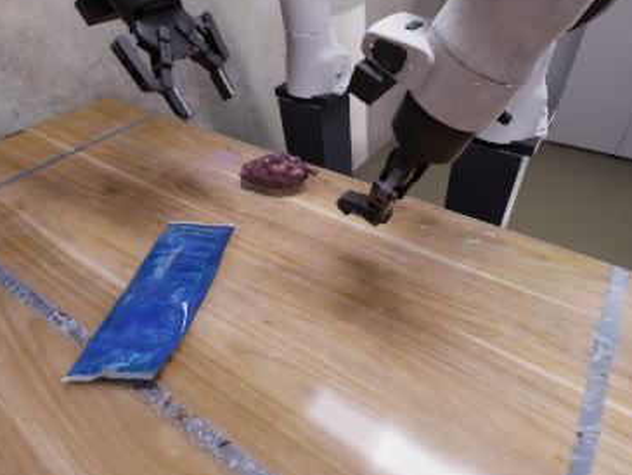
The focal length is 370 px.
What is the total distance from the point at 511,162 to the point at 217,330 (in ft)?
2.094

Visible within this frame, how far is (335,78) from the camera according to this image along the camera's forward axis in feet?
3.157

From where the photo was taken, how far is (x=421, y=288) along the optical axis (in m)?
0.482

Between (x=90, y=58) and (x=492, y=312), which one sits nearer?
(x=492, y=312)

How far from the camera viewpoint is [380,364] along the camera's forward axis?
0.408m

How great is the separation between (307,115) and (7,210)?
2.149ft

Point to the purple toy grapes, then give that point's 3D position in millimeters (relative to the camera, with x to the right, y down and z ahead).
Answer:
[281, 172], at (-50, -109, 642)

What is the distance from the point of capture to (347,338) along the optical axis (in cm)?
43.9

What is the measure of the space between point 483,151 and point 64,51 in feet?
3.439

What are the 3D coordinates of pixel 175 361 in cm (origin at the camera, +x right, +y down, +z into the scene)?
(-15.9, 14.9, 44.7)

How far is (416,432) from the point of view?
349 millimetres

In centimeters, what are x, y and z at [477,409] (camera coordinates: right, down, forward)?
(17.1, 18.0, 35.6)

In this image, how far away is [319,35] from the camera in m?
0.884

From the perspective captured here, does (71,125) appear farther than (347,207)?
Yes

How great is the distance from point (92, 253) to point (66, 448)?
11.97 inches

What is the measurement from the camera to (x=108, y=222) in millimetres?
669

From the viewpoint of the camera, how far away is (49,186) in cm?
77.8

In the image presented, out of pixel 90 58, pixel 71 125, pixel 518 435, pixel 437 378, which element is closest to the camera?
pixel 518 435
